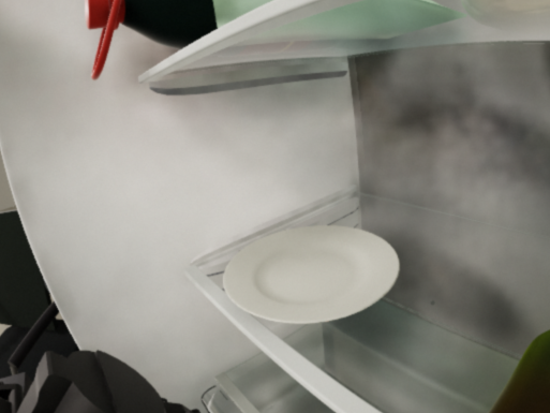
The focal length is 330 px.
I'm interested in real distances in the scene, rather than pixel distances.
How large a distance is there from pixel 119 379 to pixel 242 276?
15.6 cm

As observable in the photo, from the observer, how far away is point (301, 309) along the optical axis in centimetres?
23.2

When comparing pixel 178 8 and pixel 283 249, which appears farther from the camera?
pixel 283 249

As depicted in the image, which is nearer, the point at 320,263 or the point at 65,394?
the point at 65,394

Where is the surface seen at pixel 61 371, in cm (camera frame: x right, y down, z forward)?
(-9.6, 7.7, 11.3)

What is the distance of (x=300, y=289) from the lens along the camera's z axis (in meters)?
0.269

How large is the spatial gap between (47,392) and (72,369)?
0.018 meters

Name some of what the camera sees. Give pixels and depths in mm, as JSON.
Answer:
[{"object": "white round plate", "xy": [324, 290], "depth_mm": 262}]

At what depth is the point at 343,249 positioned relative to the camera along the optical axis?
31.6cm

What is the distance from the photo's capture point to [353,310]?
0.216 m

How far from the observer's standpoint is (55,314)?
88.7 centimetres

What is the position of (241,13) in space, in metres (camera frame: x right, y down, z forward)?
(-0.017, -0.099, 0.146)

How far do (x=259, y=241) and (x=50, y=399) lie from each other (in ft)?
0.834

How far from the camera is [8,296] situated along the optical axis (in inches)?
40.27

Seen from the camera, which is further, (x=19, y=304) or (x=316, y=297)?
(x=19, y=304)

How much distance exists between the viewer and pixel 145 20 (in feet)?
0.640

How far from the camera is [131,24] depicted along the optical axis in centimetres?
19.8

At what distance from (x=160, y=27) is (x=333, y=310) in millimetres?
241
